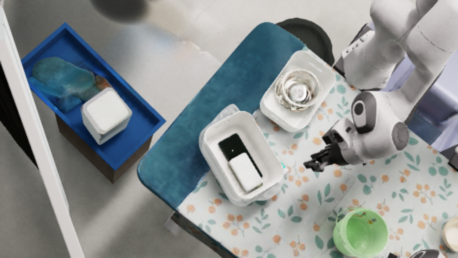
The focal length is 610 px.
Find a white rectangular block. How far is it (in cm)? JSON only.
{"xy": [245, 166], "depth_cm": 185.6}
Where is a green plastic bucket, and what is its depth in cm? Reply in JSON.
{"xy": [366, 238], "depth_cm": 192.3}
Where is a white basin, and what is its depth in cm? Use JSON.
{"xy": [293, 117], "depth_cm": 198.5}
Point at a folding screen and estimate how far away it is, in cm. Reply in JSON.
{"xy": [28, 135], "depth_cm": 79.4}
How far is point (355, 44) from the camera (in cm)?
208.3
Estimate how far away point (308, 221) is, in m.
1.901
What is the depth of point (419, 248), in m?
1.949
